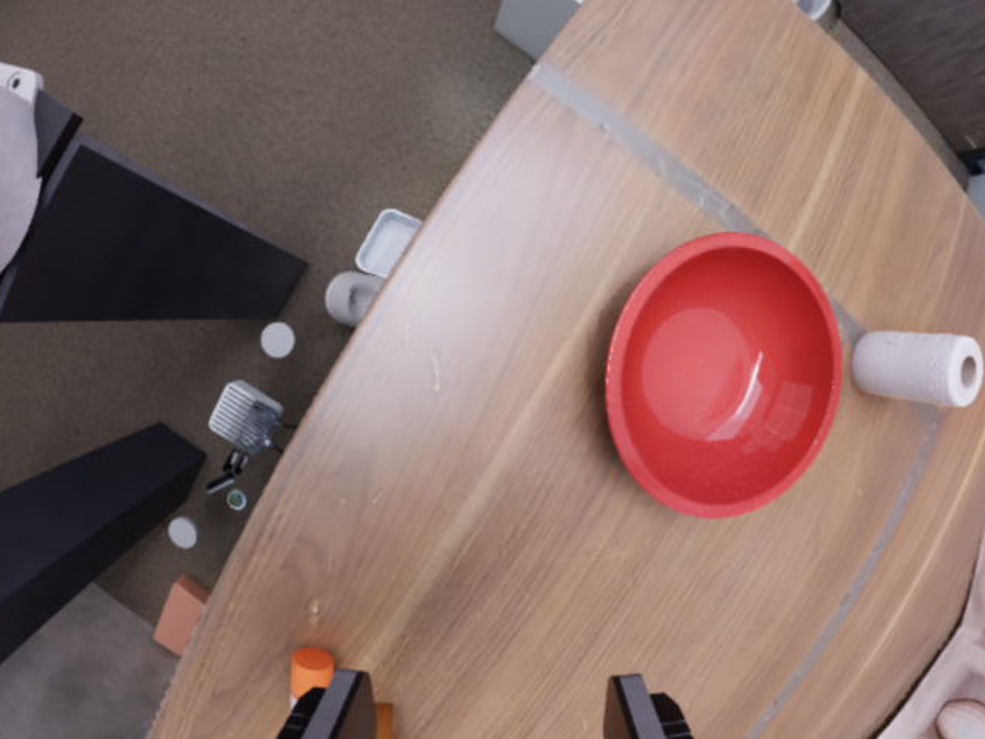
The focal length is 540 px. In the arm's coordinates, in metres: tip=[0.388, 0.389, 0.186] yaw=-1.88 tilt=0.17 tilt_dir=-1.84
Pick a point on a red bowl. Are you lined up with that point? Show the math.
Red bowl: pixel (695, 343)
Going straight down, the gripper lands at: (439, 466)
Gap right in the image ≈ 0.164 m
Gap up in the image ≈ 0.072 m
Image right, in the arm's axes = (cos(yaw), sin(yaw)) = (cos(-1.88), sin(-1.88)) = (-0.304, -0.953)
Image up, in the arm's axes = (-sin(yaw), cos(yaw)) = (0.953, -0.304)
Move = gap right × image right + gap up × image up = 0.164 × (-0.304, -0.953) + 0.072 × (0.953, -0.304) = (0.019, -0.178) m
Goal = tip + move = (0.388, 0.389) + (0.019, -0.178) = (0.407, 0.211) m
Distance to move = √(0.019² + (-0.178)²) = 0.179 m
Lined up (within 0.02 m)? 0.179 ≥ 0.02, so no
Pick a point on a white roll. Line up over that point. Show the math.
White roll: pixel (935, 362)
Going straight down, the gripper lands at: (439, 466)
Gap right in the image ≈ 0.311 m
Gap up in the image ≈ 0.063 m
Image right, in the arm's axes = (cos(yaw), sin(yaw)) = (cos(-1.88), sin(-1.88)) = (-0.304, -0.953)
Image up, in the arm's axes = (-sin(yaw), cos(yaw)) = (0.953, -0.304)
Move = gap right × image right + gap up × image up = 0.311 × (-0.304, -0.953) + 0.063 × (0.953, -0.304) = (-0.035, -0.316) m
Goal = tip + move = (0.388, 0.389) + (-0.035, -0.316) = (0.353, 0.073) m
Distance to move = √((-0.035)² + (-0.316)²) = 0.318 m
Lined up to begin with (within 0.02 m)? 0.318 ≥ 0.02, so no
